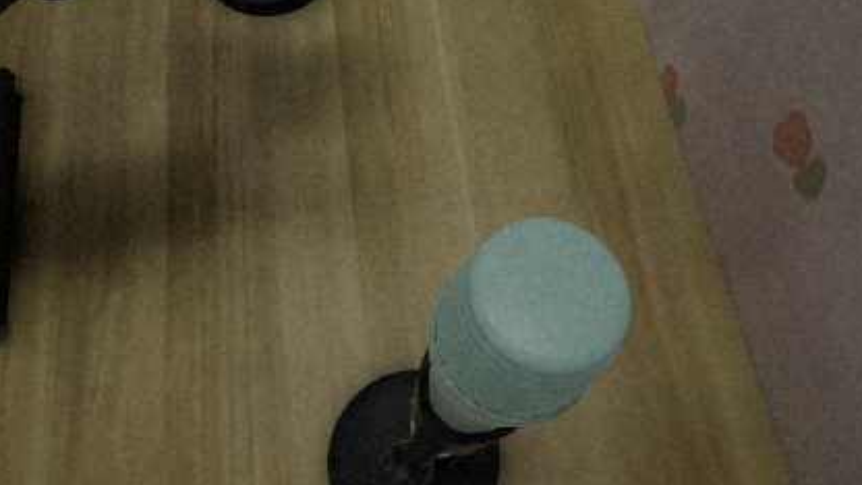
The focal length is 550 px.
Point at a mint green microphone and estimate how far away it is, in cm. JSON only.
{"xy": [535, 282], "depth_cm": 11.6}
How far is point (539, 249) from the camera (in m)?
0.120
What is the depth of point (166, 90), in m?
0.452
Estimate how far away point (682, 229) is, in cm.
43.3
